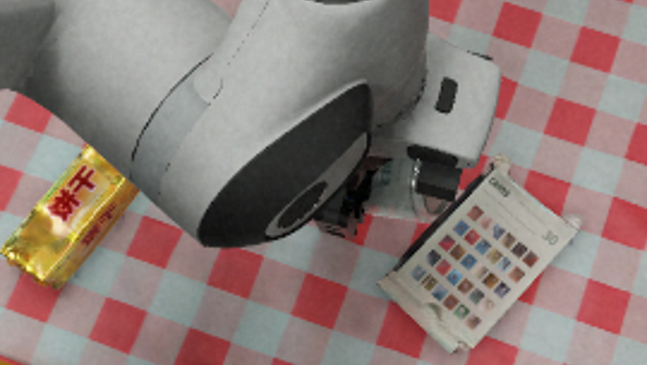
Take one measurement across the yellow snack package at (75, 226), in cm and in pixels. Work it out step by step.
Physical span ~ 6.5 cm
Opposite edges: (42, 199), (98, 245)
Span in the image = sqrt((98 - 42)**2 + (245 - 199)**2) = 72 px
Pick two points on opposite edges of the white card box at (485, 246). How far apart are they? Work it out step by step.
Physical span ~ 15.8 cm
Opposite edges: (417, 324), (531, 196)
Span in the image = sqrt((531 - 417)**2 + (324 - 196)**2) = 171 px
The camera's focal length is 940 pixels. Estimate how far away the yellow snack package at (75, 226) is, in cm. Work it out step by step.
Distance = focal length * physical span / span in the image = 940 * 6.5 / 72 = 84.9 cm
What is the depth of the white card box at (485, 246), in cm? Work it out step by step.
Distance = focal length * physical span / span in the image = 940 * 15.8 / 171 = 86.9 cm
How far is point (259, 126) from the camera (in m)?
0.42
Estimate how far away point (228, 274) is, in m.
0.84
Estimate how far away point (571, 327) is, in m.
0.84
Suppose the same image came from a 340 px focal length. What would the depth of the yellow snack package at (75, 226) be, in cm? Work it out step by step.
Distance = focal length * physical span / span in the image = 340 * 6.5 / 72 = 30.7 cm
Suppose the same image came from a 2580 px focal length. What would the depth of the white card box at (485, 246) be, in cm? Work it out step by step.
Distance = focal length * physical span / span in the image = 2580 * 15.8 / 171 = 238.4 cm
